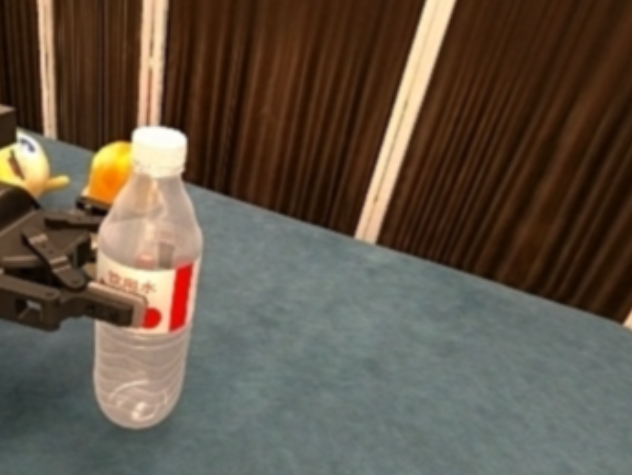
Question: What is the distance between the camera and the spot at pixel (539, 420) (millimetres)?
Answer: 506 millimeters

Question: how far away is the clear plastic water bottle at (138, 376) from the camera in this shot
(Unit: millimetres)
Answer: 311 millimeters

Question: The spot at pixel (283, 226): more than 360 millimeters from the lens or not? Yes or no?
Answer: Yes

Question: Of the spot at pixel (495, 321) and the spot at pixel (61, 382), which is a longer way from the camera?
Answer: The spot at pixel (495, 321)

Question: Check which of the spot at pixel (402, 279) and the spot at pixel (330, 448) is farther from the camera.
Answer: The spot at pixel (402, 279)

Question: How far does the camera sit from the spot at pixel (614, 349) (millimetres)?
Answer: 663 millimeters

